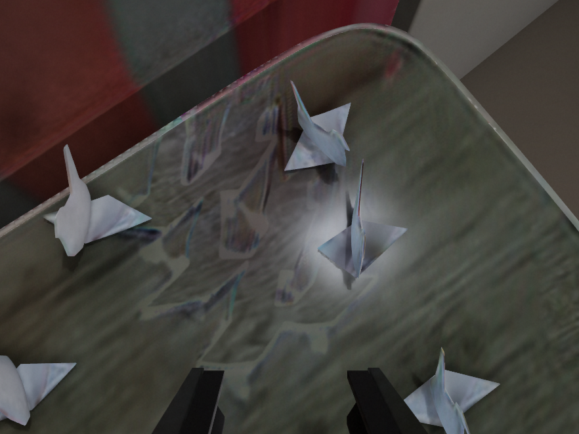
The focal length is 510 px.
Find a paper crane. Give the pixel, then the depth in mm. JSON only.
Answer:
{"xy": [343, 248], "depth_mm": 280}

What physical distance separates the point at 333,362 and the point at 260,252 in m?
0.07

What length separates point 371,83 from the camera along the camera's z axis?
1.014 ft

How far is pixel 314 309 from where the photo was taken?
27.2 centimetres

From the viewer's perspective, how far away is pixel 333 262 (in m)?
0.28

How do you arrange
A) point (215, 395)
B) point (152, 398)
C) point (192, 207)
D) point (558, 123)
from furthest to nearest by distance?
point (558, 123)
point (192, 207)
point (152, 398)
point (215, 395)

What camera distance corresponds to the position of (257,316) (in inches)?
10.64

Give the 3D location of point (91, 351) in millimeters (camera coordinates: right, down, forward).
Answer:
(-103, 70, 263)

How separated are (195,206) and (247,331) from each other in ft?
0.24

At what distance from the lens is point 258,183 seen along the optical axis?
0.952ft

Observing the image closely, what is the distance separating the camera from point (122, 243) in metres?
0.28

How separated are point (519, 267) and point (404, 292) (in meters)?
0.07

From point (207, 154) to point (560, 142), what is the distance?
1041 millimetres

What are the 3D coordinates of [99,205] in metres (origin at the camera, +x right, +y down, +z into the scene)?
(-0.106, -0.006, 0.282)

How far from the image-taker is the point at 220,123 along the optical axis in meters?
0.30

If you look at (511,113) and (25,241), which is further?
(511,113)

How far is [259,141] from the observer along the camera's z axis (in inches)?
11.70
